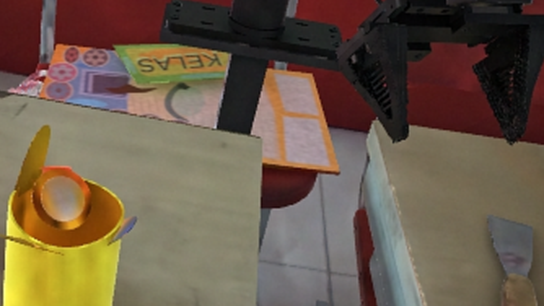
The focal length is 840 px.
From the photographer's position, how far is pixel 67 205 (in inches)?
19.15

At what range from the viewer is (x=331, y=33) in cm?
99.7

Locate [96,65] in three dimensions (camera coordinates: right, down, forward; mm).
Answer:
(-307, -153, 1462)

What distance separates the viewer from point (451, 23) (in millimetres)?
636

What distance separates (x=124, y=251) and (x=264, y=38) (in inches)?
15.19

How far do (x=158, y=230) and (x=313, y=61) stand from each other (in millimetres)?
360

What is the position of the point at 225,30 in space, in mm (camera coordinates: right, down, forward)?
(-53, -136, 948)

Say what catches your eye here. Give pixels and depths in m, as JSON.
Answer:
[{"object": "bright yellow cup", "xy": [80, 266], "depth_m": 0.457}]

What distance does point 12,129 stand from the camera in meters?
0.744

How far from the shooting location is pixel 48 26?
1.477 meters

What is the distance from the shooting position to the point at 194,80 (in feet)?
4.884

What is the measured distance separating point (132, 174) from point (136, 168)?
0.011 m

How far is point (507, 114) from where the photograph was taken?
65.4 centimetres

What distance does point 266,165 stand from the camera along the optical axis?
1318mm
